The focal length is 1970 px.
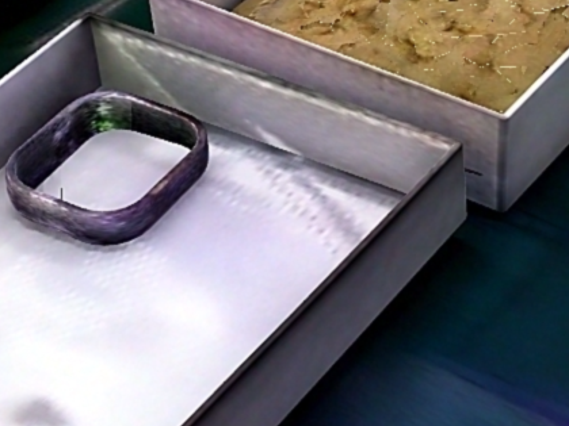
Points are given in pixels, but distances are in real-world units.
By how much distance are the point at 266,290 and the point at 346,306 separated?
3.0 cm

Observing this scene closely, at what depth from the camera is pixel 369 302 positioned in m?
0.46

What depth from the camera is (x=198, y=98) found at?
52.2cm

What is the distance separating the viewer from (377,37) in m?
0.54

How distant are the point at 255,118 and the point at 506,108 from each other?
65 millimetres

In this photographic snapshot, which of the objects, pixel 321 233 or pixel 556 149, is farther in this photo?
pixel 556 149

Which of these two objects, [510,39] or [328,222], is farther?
[510,39]

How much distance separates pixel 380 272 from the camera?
457 mm

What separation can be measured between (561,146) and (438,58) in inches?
1.61

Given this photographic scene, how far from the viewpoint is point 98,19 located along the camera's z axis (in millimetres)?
525

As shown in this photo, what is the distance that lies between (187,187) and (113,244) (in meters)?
0.03

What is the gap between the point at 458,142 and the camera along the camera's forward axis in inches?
18.67

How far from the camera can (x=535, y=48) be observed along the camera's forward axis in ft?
1.75

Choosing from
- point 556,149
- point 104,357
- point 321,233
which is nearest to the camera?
point 104,357

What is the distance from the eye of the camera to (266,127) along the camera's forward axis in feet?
1.68

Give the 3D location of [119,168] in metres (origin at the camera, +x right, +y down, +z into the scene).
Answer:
(-0.043, -0.012, 0.514)

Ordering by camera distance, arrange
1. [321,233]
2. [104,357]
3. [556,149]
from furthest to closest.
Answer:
[556,149] → [321,233] → [104,357]

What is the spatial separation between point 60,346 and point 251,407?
59 millimetres

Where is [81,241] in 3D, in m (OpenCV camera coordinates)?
(-0.051, 0.007, 0.490)

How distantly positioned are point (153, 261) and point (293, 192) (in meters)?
0.04

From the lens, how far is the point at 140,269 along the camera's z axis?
481 mm

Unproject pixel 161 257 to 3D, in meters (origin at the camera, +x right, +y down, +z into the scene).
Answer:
(-0.030, 0.011, 0.484)

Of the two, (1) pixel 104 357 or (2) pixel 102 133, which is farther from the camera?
(2) pixel 102 133
